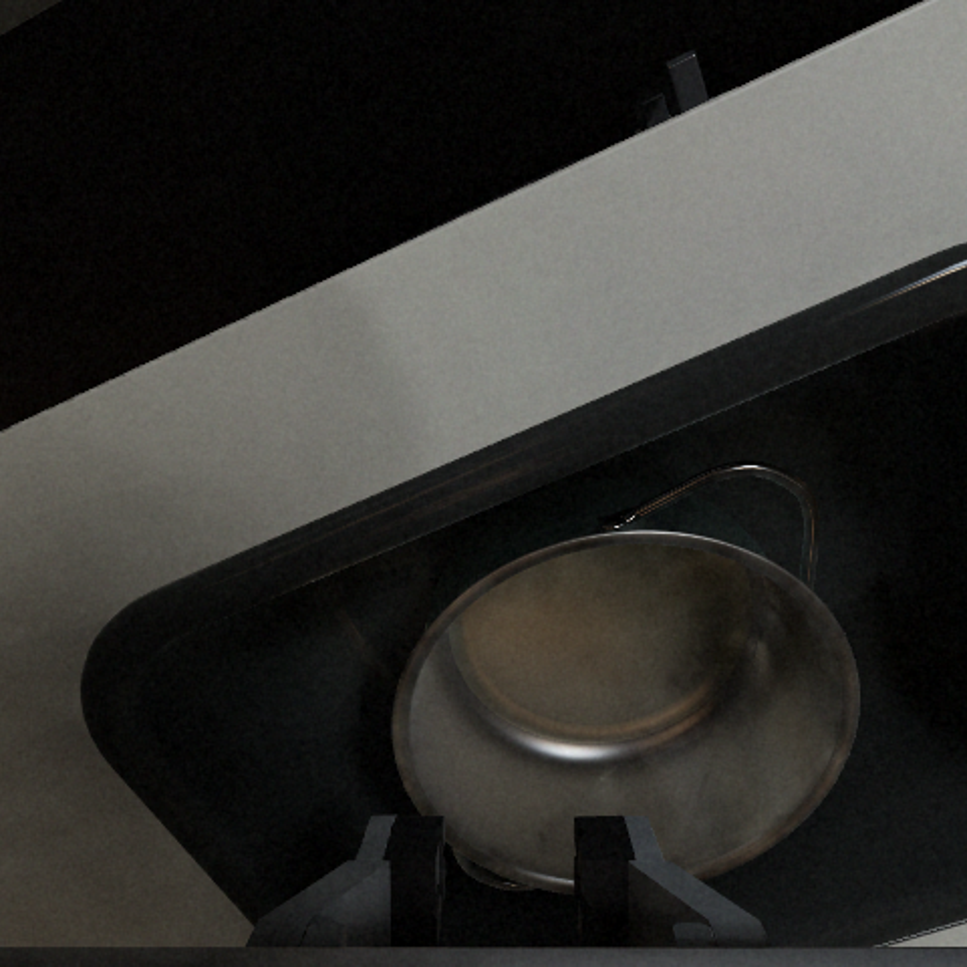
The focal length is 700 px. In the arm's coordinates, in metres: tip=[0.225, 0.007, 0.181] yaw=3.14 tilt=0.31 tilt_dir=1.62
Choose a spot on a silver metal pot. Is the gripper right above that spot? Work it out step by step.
Silver metal pot: pixel (559, 692)
Going straight down, the gripper lands at: (505, 605)
Gap right in the picture ~ 0.018 m
Gap up in the picture ~ -0.035 m
Picture right, in the arm's axes = (cos(yaw), sin(yaw)) = (cos(3.14), sin(3.14)) = (-1.000, 0.002)
Picture up, in the arm's axes = (-sin(yaw), cos(yaw)) = (-0.002, -1.000)
Move = gap right * picture right + gap up * picture up = 0.018 * (-1.000, 0.002) + (-0.035) * (-0.002, -1.000) = (-0.018, 0.035) m
Target = tip + move = (0.225, 0.007) + (-0.018, 0.035) = (0.207, 0.042) m
Distance to move = sqrt((-0.018)**2 + 0.035**2) = 0.039 m
Lined up (within 0.02 m)? 0.039 >= 0.02, so no
